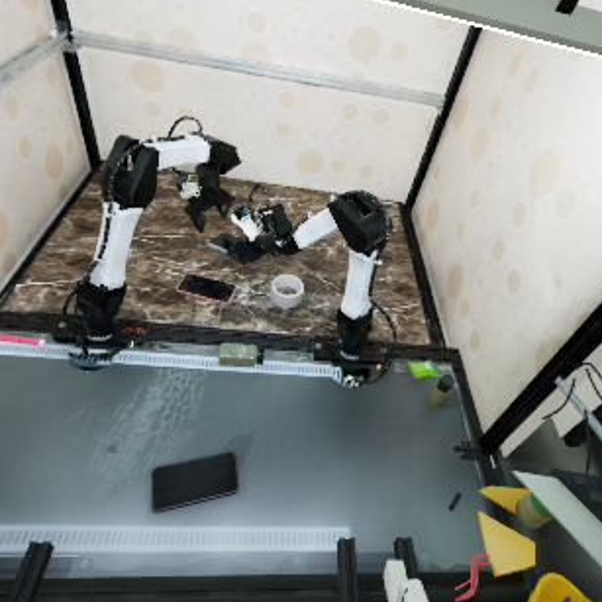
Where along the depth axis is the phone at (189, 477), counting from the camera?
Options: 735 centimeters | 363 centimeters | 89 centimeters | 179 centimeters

89 centimeters

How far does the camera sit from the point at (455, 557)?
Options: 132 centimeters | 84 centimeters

84 centimeters

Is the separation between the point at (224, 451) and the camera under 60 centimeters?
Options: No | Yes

No

